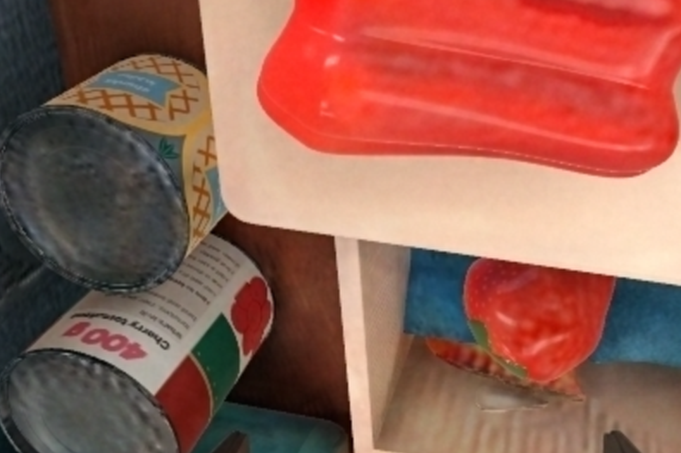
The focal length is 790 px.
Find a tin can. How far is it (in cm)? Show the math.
Pixel: (104, 174)
Edge pixels: (74, 87), (176, 270)
Size in pixels = sqrt((176 - 74)^2 + (270 - 87)^2) = 210 px
Physical size: about 6.4 cm
Distance from the camera = focal length * physical size / size in pixels = 790 * 6.4 / 210 = 24.1 cm
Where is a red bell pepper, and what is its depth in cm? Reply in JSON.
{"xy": [611, 12], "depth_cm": 10.1}
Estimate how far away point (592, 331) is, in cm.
21.0
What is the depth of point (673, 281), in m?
0.160
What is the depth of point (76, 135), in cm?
23.5
